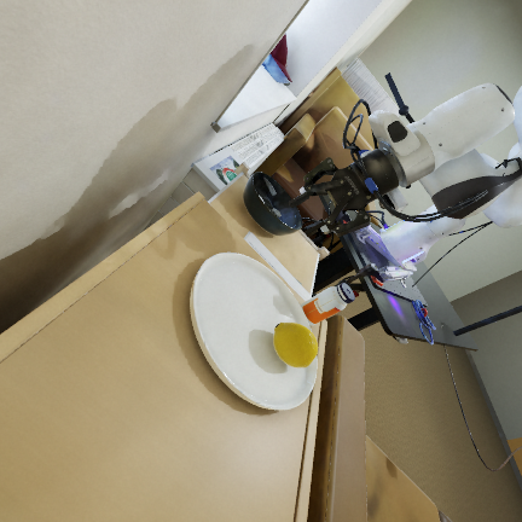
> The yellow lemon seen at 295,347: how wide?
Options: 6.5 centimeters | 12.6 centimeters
6.5 centimeters
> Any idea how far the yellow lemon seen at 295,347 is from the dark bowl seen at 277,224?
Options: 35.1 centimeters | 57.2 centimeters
35.1 centimeters
